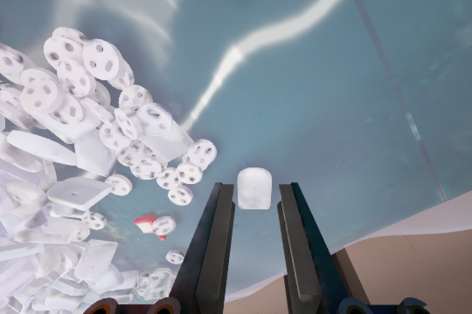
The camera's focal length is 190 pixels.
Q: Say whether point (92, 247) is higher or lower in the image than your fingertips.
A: Lower
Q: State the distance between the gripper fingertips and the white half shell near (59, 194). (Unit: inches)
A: About 5.3 inches
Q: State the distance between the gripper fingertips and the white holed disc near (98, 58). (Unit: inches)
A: About 4.3 inches
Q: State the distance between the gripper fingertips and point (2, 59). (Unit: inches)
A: About 5.7 inches
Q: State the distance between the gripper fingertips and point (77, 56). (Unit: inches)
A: About 4.7 inches
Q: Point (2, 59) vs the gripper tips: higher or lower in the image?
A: Higher
